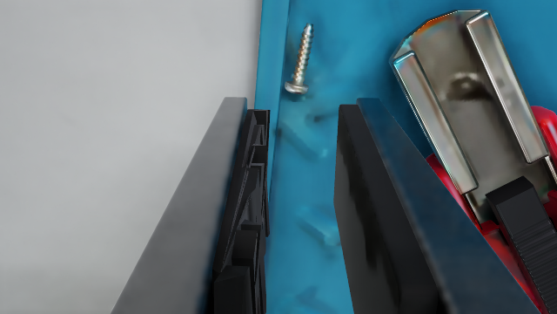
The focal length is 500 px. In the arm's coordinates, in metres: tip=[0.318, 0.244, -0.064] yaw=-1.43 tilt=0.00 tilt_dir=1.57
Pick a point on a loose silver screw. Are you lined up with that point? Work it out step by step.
Loose silver screw: at (303, 51)
Spot straight below the gripper: (297, 110)
Offset right in the image ≈ 0.001 m
Offset up in the image ≈ 0.013 m
Image right, in the arm's axes = (cos(yaw), sin(yaw)) = (cos(-1.43), sin(-1.43)) = (0.140, -0.990)
Image up, in the arm's axes = (-sin(yaw), cos(yaw)) = (0.990, 0.140)
Move = offset right * image right + offset up * image up = 0.001 * (0.140, -0.990) + 0.013 * (0.990, 0.140) = (0.013, 0.001) m
New position = tip + move = (0.318, 0.244) + (0.013, 0.001) = (0.331, 0.245) m
Distance to move = sqrt(0.013^2 + 0.001^2) = 0.013 m
Lined up (within 0.02 m)? 0.013 < 0.02, so yes
